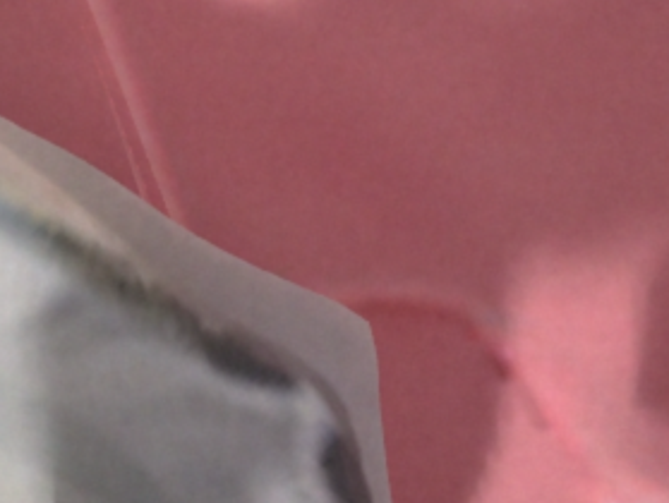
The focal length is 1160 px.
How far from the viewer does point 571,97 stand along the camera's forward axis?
0.463 feet

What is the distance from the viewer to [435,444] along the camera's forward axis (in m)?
0.163

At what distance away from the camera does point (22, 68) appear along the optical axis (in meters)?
0.157

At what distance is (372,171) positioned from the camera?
150mm

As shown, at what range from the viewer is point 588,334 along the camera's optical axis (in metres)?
0.151

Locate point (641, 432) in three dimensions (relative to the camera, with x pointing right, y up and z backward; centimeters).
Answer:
(3.9, -2.3, -15.5)

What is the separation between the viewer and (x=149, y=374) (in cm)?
10.3

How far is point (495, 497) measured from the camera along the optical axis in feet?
0.537

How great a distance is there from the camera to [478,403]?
0.522ft

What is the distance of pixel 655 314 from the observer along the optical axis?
0.487 ft

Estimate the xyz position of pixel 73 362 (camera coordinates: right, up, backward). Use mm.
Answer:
(-25, -10, -108)

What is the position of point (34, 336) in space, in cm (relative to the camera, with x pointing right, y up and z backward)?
(-2.9, -0.8, -11.0)
